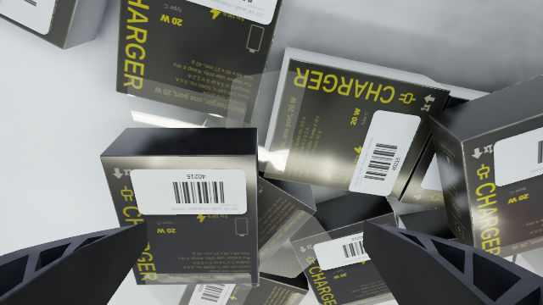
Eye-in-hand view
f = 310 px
As the crow flies, the black box at (316, 145) to the spot at (173, 85) is nine centimetres.
Straight-line distance, the spot at (170, 219) to the spot at (138, 71): eight centimetres.
Between the black box at (316, 145) and the spot at (465, 169), the nearer to the camera turns out to be the spot at (465, 169).
The spot at (170, 219) appears at a camera distance of seventeen centimetres.
The actual distance between the spot at (199, 246) and the spot at (166, 252) is close to two centimetres.
In the real scene, the spot at (465, 169) and the spot at (350, 243) are separated by ten centimetres, point to point.
Given the spot at (350, 243) and the spot at (199, 246), the farther one from the lens is the spot at (350, 243).
The depth of the spot at (173, 85) is seventeen centimetres.
